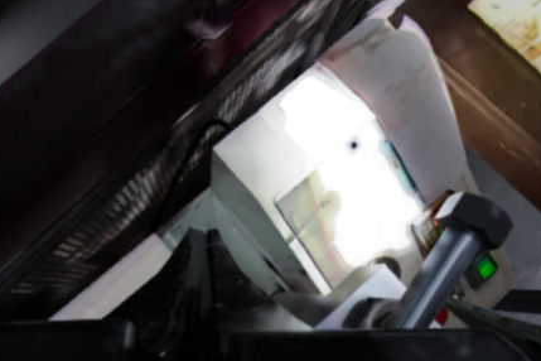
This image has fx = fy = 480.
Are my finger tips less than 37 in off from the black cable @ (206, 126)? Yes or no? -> Yes.
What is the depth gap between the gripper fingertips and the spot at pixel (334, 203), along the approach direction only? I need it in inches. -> 6.0 in.
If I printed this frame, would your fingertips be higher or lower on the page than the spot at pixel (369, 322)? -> Higher.
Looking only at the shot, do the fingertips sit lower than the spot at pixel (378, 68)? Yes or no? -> Yes.
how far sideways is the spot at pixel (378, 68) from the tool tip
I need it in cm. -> 13.8 cm to the right.
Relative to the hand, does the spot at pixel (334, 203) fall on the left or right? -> Right.
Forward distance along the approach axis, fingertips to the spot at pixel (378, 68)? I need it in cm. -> 23.1 cm.
